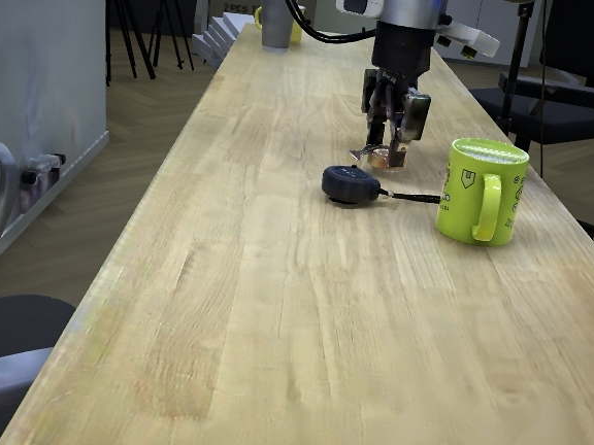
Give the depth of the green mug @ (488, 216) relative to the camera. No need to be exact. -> It's 0.72 meters away.
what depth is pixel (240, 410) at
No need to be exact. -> It's about 0.49 meters away.
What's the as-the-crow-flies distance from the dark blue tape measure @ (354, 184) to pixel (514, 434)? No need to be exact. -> About 0.39 meters, straight-line.
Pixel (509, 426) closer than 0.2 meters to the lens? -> No
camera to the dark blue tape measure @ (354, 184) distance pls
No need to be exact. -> 0.82 meters.
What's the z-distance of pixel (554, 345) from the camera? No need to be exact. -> Somewhere near 0.60 meters.
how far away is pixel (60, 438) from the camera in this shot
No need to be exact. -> Close to 0.45 meters.
